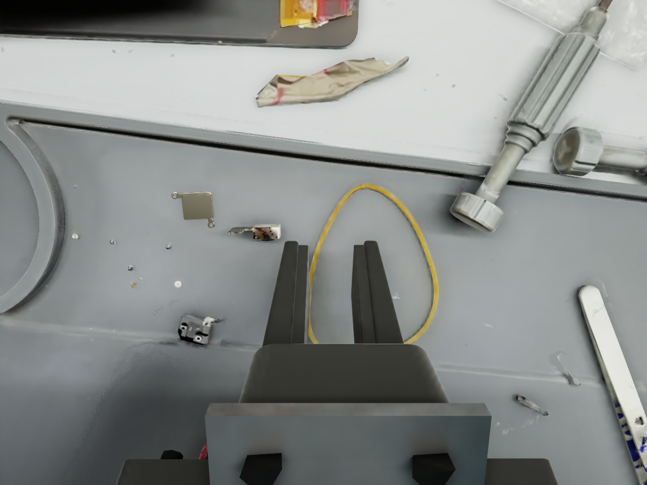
Where along the depth axis is the yellow rubber band at (x=384, y=191), counting from the camera? Answer in a sentence.
Looking through the camera, the yellow rubber band at (x=384, y=191) is about 170 millimetres away.

I'm checking: the spot at pixel (x=527, y=473) further than 200 millimetres from the camera? Yes or no?
no

i need the depth for the small cover plate at (x=200, y=209)
Answer in a sentence.
The distance from the camera to the small cover plate at (x=200, y=209) is 169 millimetres.

